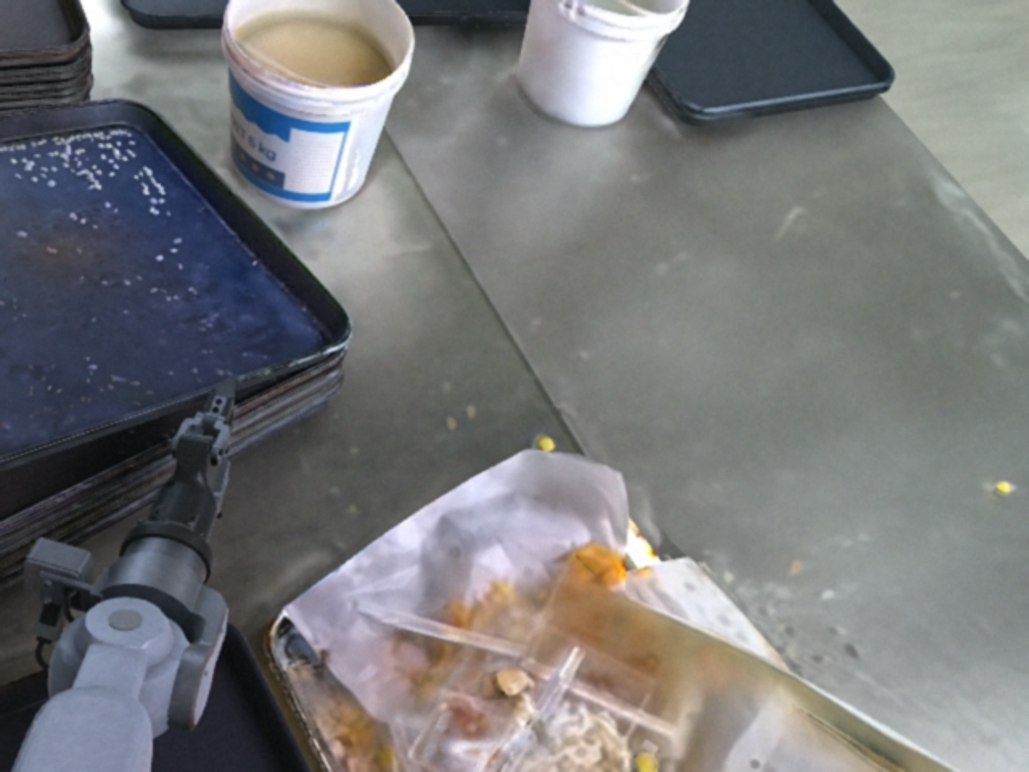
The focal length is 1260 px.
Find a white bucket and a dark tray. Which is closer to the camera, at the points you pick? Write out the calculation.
White bucket: at (336, 61), depth ≈ 142.8 cm
Dark tray: at (94, 525), depth ≈ 109.8 cm
Compare the depths: 109.8 < 142.8
Answer: dark tray
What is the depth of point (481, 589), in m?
1.163
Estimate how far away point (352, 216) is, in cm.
146.9
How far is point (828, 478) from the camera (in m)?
1.403
